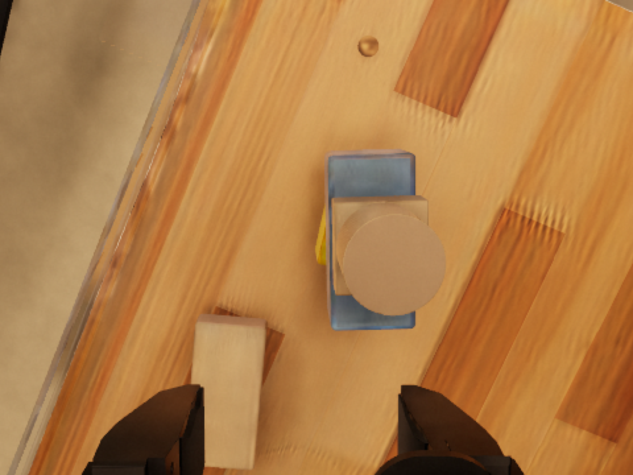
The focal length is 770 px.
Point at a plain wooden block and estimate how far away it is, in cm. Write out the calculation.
Location: (238, 362)
Edges: (218, 466), (231, 316)
Size in pixels = sqrt((231 - 218)^2 + (466 - 316)^2) = 151 px
True size: about 6.3 cm
Depth = focal length * true size / size in pixels = 770 * 6.3 / 151 = 32.1 cm
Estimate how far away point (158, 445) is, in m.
0.16
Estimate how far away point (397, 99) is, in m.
0.31
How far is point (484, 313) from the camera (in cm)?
32.3
